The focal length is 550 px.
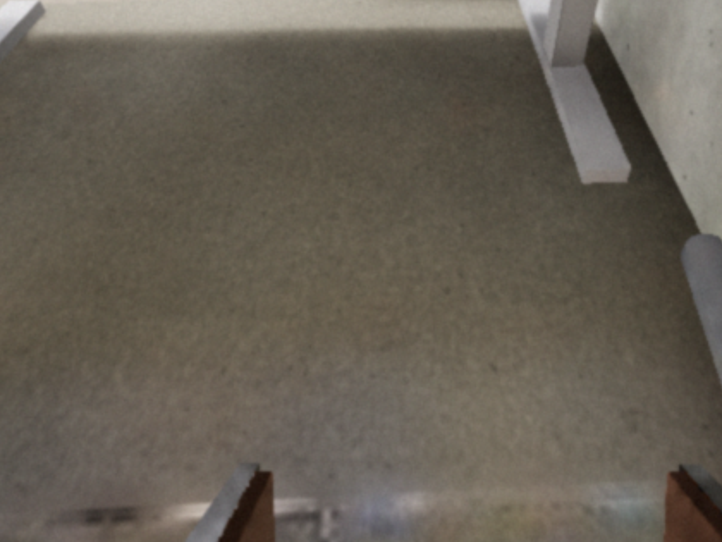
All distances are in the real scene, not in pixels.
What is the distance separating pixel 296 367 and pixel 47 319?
33.7cm

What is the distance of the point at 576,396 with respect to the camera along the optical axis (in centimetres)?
61.0

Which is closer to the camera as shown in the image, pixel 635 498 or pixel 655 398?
pixel 635 498

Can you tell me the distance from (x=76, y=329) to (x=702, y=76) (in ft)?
2.928

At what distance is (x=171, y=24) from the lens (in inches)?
47.80

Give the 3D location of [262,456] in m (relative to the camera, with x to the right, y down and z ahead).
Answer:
(-0.099, 0.191, 0.617)

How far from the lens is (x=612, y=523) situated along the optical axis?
0.533m

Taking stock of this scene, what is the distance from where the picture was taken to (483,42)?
1068 mm

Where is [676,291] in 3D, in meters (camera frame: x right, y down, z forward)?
(0.410, 0.026, 0.672)

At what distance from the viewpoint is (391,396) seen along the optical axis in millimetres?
638

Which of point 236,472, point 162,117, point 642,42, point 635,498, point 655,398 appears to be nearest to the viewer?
point 236,472

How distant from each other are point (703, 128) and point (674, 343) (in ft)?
1.001

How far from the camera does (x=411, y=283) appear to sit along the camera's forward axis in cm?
72.7

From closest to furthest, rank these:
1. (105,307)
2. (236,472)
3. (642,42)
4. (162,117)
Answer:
(236,472), (105,307), (642,42), (162,117)

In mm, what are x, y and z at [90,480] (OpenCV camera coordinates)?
(-272, 211, 626)

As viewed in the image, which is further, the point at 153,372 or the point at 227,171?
the point at 227,171

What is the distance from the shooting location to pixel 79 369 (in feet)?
2.323

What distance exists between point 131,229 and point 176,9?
691 millimetres

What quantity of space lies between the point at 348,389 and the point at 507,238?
0.304 metres

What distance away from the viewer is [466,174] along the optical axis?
839 millimetres

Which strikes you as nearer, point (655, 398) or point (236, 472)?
point (236, 472)

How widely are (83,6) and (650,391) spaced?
1.420 meters

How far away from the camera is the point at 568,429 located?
1.936 ft
